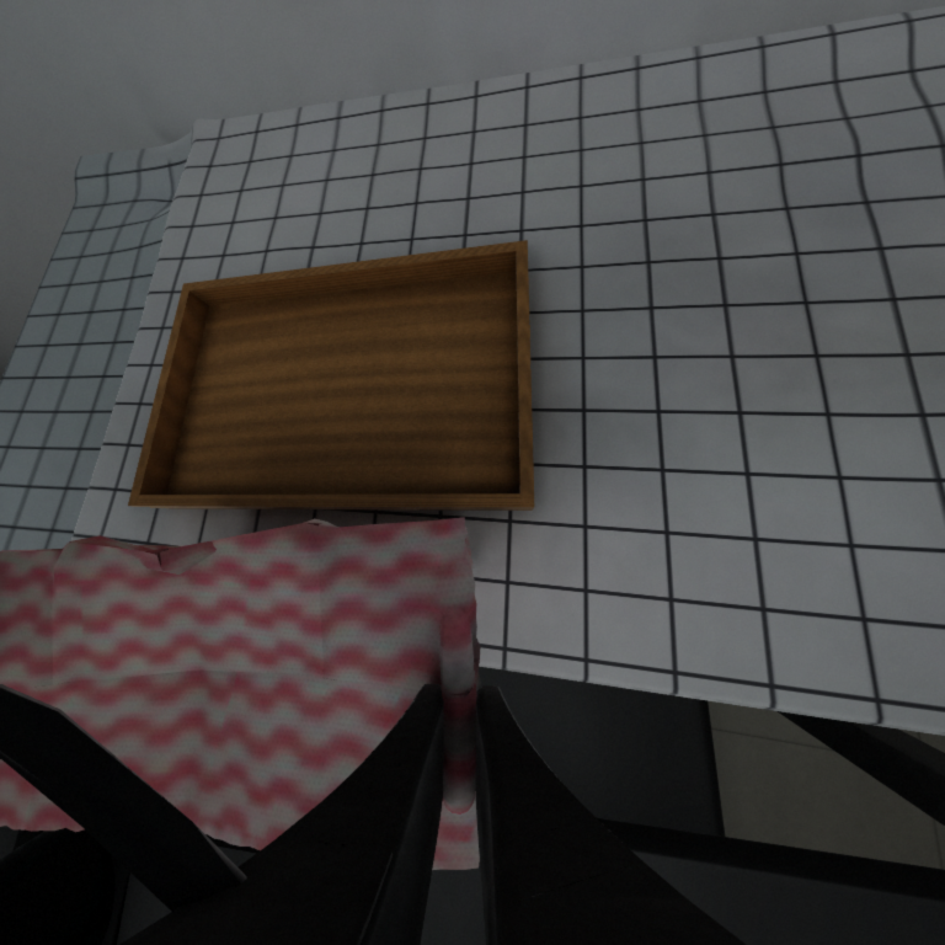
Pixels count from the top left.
For the gripper to line up with the wooden tray wall at pixel x=181, y=359, what vertical move in the gripper frame is needed in inches? Roughly is fine. Answer in a sentence. That's 7 inches up, gripper frame.
Give the along-axis distance from the fingertip plane to the wooden tray wall at pixel x=181, y=359. Answer in inches. Roughly is fine. Tell me briefly. 6 inches along the approach axis.
Quick one: lateral offset from the jaws to the wooden tray wall at pixel x=181, y=359 in inches? Roughly is fine. Tell me briefly. Maybe 9 inches left.
